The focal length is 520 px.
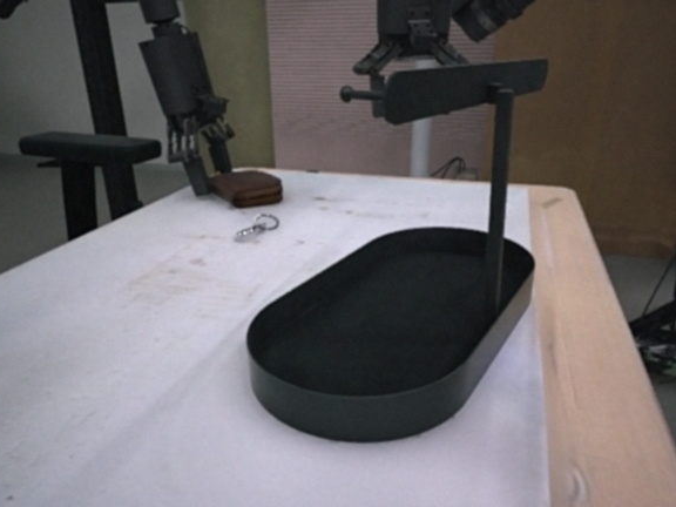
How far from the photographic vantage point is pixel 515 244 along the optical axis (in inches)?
19.02

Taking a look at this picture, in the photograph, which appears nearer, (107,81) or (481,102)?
(481,102)

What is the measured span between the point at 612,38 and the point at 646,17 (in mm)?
118

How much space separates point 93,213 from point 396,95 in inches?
31.67

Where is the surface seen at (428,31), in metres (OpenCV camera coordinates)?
(0.111, -0.270, 0.632)

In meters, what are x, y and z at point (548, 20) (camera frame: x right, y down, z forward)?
(0.768, -0.848, 1.891)

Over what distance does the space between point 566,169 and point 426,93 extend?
202.0 centimetres

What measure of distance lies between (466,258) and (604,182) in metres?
1.80

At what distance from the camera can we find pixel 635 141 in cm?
196.0

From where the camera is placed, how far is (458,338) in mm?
386

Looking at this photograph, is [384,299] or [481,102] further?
[384,299]

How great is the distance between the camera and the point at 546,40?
1.92 m

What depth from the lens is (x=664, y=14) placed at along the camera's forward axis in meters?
1.79

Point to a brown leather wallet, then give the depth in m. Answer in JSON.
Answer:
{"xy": [234, 188], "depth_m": 0.698}

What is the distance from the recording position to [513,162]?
2113 millimetres

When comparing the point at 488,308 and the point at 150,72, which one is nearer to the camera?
the point at 488,308

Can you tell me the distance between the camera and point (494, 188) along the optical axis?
0.34 m

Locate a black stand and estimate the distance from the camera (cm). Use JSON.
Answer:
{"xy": [438, 303], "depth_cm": 43.8}

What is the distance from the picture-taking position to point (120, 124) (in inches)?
75.58

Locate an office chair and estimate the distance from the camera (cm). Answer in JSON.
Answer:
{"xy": [74, 171], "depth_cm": 85.5}
